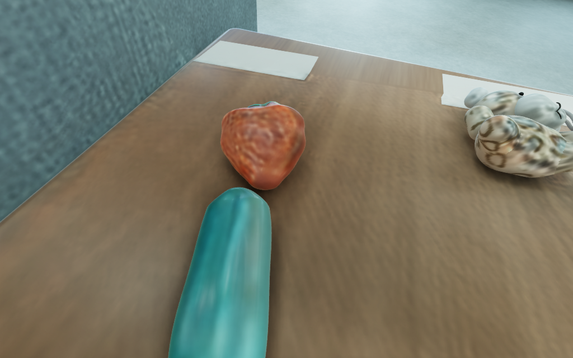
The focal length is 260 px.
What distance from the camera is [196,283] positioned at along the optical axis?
8.0 centimetres

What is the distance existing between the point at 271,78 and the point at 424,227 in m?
0.15

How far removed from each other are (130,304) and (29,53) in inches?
4.73

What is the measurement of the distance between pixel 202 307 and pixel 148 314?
3.5cm

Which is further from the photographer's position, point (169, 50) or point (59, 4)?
point (169, 50)

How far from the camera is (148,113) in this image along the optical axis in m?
0.17

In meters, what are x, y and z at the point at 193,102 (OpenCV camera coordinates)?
(-0.063, -0.052, 0.177)

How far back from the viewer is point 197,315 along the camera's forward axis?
73 mm

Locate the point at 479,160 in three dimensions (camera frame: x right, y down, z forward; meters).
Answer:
(0.116, -0.011, 0.157)

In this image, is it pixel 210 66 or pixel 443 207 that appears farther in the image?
pixel 210 66

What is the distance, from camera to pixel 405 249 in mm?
117

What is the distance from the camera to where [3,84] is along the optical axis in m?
0.11

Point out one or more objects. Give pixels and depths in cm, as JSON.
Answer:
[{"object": "teal capsule", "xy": [237, 316], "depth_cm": 7.5}, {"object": "strawberry", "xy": [257, 158], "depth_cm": 11.2}, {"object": "leopard plush toy", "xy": [534, 141], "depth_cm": 13.1}]

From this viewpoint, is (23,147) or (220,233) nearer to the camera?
(220,233)

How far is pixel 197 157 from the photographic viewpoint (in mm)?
145

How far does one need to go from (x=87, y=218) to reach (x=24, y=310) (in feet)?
0.12

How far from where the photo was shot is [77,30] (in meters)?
0.13

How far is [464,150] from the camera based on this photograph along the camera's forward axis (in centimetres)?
16.2
